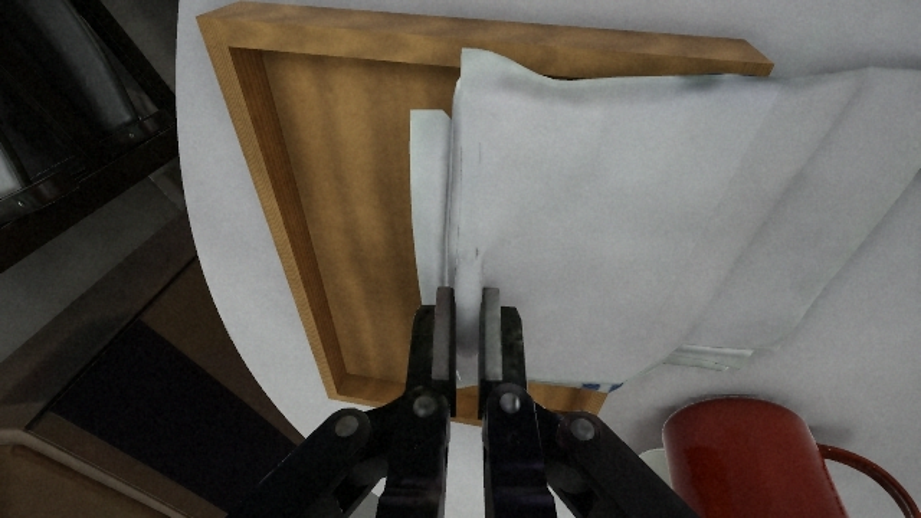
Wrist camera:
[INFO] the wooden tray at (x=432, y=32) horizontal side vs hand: left
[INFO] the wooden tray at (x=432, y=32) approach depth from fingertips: 1.6 inches
